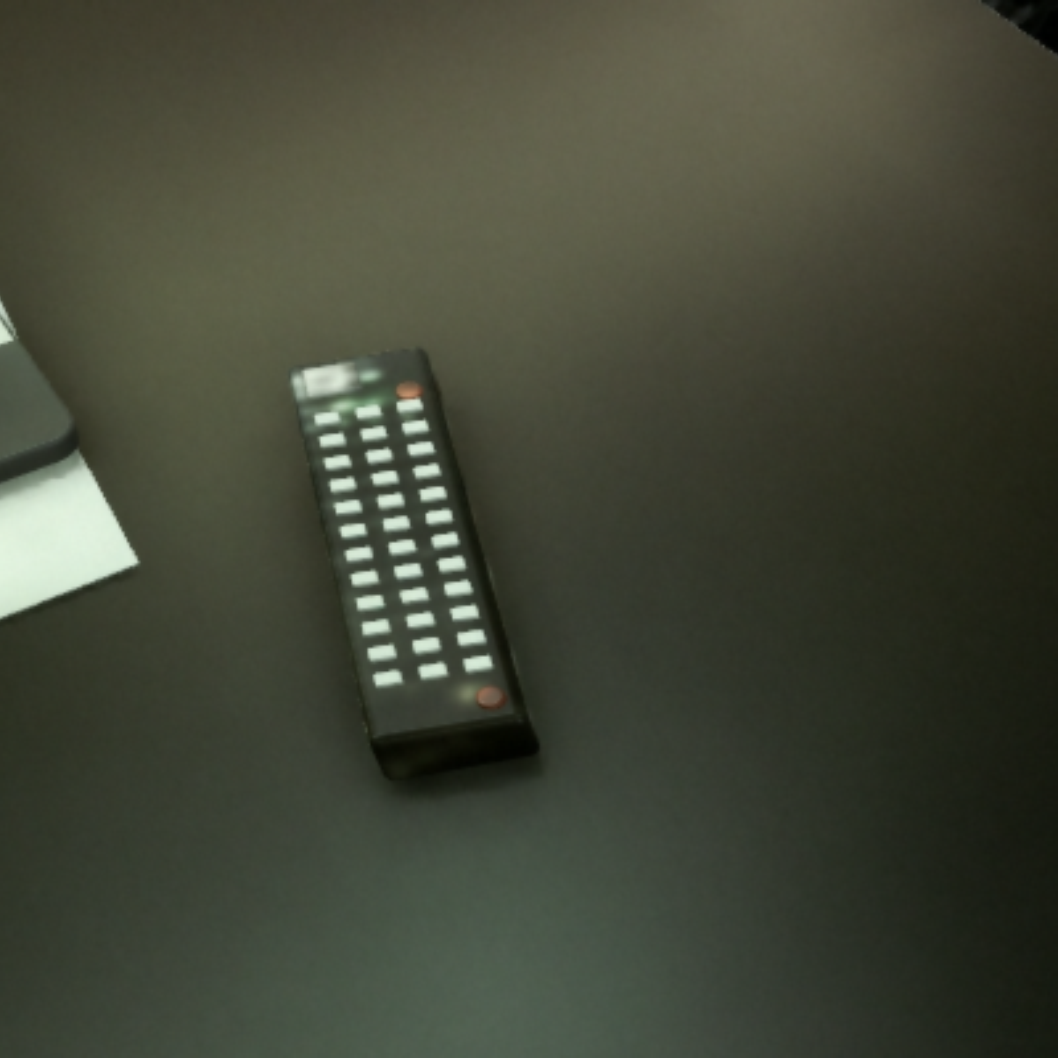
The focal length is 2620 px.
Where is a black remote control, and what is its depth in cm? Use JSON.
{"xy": [406, 464], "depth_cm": 80.9}
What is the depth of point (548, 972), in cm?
69.8
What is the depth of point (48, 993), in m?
0.708
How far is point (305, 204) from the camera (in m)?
0.941
